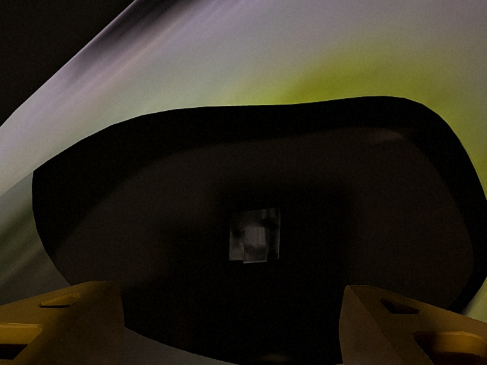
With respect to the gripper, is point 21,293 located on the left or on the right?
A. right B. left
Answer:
B
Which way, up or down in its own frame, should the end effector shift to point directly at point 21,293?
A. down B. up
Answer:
A
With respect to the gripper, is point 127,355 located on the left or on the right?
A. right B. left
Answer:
B
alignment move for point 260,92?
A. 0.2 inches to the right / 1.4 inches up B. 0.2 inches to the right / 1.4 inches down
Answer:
A
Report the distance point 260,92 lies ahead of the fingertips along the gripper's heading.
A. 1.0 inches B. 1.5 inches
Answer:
A
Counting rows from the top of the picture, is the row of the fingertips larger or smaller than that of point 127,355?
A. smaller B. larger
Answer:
A
